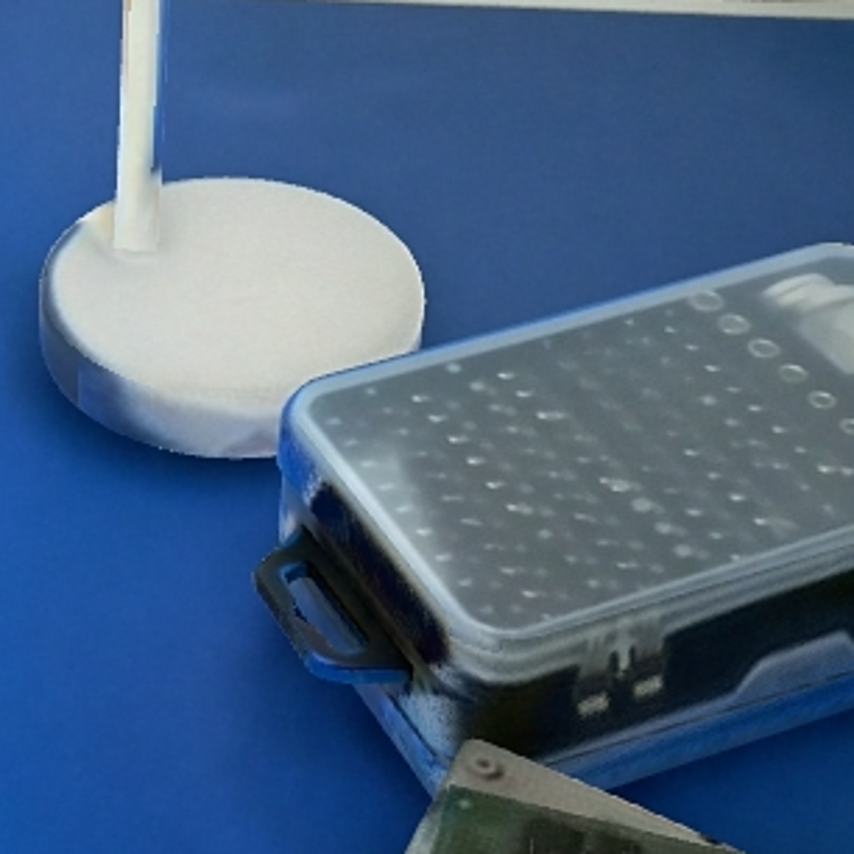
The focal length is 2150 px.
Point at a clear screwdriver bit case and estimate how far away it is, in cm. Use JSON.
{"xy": [565, 484], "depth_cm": 43.6}
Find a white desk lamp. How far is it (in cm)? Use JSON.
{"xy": [230, 302], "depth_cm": 53.1}
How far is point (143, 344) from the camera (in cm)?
51.8
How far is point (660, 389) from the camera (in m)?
0.460
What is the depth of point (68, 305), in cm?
53.1
